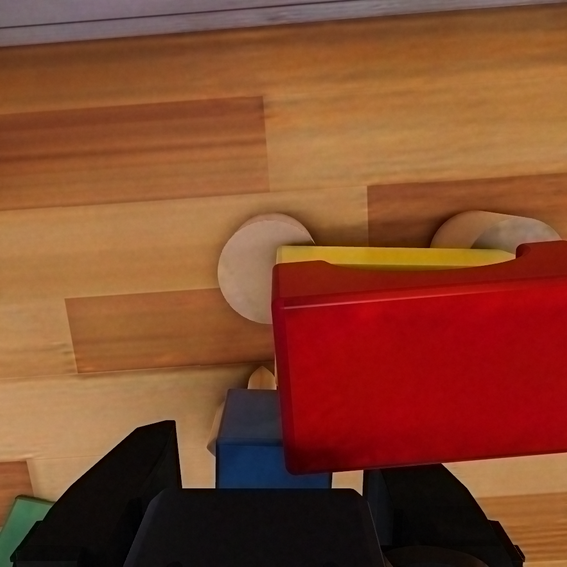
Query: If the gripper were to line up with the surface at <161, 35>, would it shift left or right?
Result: Left.
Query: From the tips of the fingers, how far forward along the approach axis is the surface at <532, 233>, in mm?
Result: 7 mm.
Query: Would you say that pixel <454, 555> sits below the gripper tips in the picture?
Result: Yes.
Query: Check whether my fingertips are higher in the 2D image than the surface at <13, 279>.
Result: No.
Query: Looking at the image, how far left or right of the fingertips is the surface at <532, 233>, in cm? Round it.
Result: Right: 7 cm.
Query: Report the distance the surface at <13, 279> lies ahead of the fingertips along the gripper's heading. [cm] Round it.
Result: 4 cm.
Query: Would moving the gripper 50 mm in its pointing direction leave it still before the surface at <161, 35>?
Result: No.
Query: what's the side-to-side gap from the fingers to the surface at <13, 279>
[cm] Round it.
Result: Left: 9 cm.
